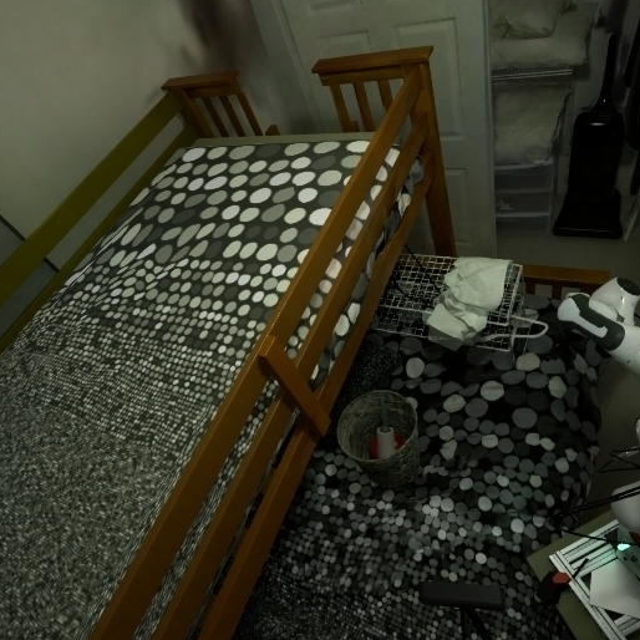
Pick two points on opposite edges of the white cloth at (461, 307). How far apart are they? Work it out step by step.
True span ≈ 35.5 cm
Edge pixels: (440, 344), (490, 258)
Span in the image = √((490 − 440)² + (344 − 258)²) = 99 px
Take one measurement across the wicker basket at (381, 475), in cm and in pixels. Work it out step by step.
True span ≈ 34.7 cm
Edge pixels: (352, 400), (418, 470)
Span in the image = √((418 − 352)² + (470 − 400)²) = 96 px
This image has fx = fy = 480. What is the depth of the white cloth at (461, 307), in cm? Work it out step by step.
Depth = focal length × true span / span in the image = 480 × 35.5 / 99 = 172.1 cm
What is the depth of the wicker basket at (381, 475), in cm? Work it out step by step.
Depth = focal length × true span / span in the image = 480 × 34.7 / 96 = 173.5 cm
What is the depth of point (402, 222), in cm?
149.2
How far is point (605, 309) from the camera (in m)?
1.196
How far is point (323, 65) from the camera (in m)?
1.547
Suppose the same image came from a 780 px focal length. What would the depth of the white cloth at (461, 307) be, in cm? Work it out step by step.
Depth = focal length × true span / span in the image = 780 × 35.5 / 99 = 279.7 cm
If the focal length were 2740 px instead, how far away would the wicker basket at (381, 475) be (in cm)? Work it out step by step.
Depth = focal length × true span / span in the image = 2740 × 34.7 / 96 = 990.4 cm
